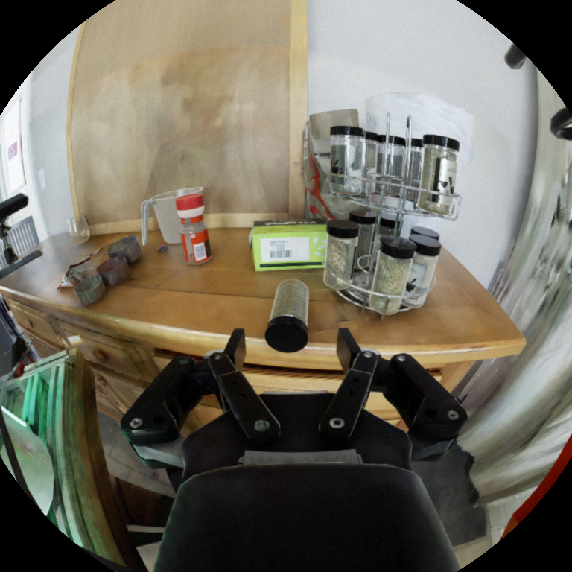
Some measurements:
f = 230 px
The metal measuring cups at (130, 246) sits 40.7 cm from the camera.
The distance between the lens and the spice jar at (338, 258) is 29.5 cm.
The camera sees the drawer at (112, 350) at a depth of 40.4 cm.
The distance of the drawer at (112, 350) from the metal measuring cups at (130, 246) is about 24.0 cm.
